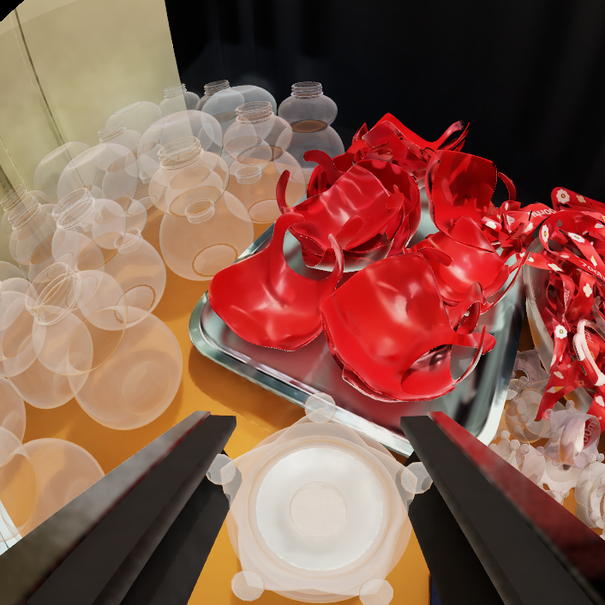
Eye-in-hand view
### Is distance camera to point (367,350) smaller than 20 in? Answer yes or no.
Yes.

### Where along the depth axis is the translucent bottle at (205,243), counting from the camera? Answer in a sentence.
That's 11.1 in.

### What's the distance to the red curved plastic shell at (452,188) from the camera position? Tell me briefly.
11.7 in or so.

### What depth would a depth sensor at the camera report for point (601,350)? Tell me briefly.
Depth: 7.0 in.

### Does point (356,335) or point (443,212) sit farther from the camera? Tell me briefly.
point (443,212)

